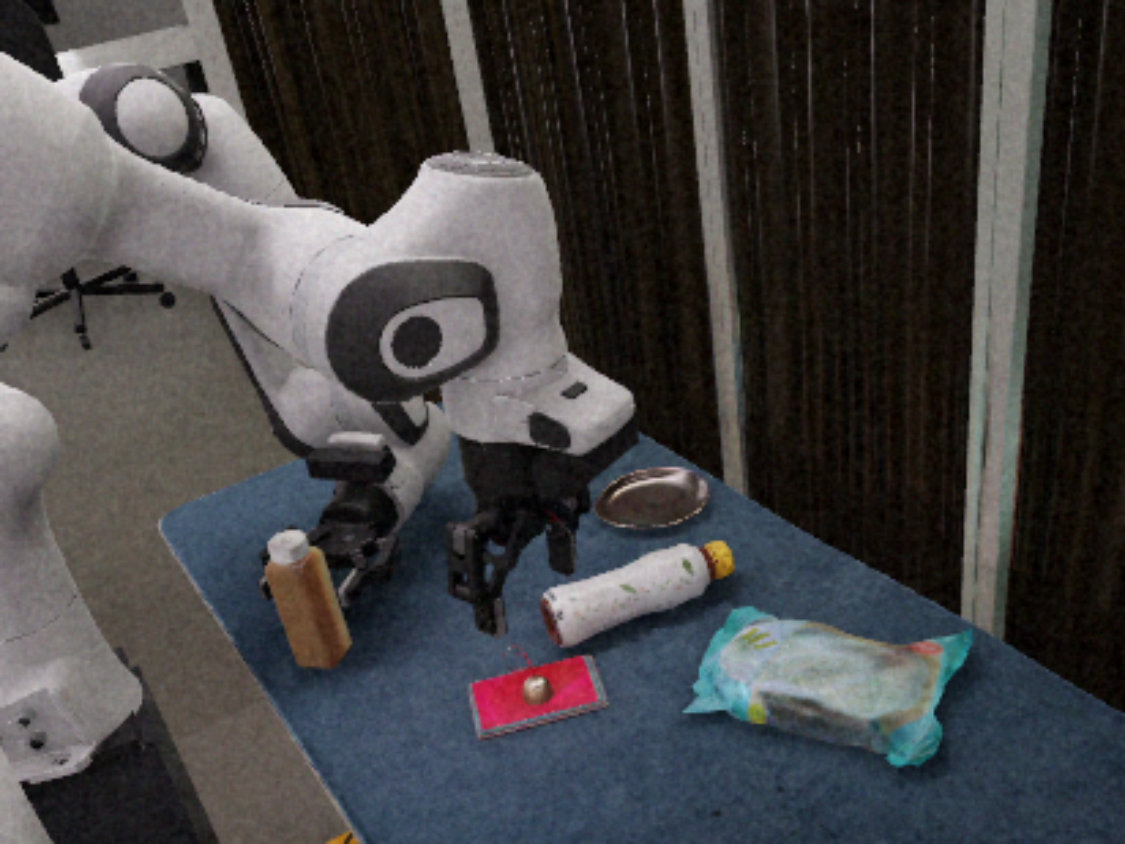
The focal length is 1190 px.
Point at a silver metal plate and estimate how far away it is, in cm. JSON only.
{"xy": [681, 487], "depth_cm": 145.9}
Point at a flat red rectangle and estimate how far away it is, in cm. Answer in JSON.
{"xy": [580, 684], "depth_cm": 117.0}
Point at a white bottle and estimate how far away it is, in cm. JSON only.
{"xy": [651, 588], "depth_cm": 122.1}
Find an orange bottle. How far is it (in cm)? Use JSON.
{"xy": [296, 588], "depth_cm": 119.4}
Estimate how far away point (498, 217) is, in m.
0.711
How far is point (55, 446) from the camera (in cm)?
102.1
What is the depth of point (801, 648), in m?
1.121
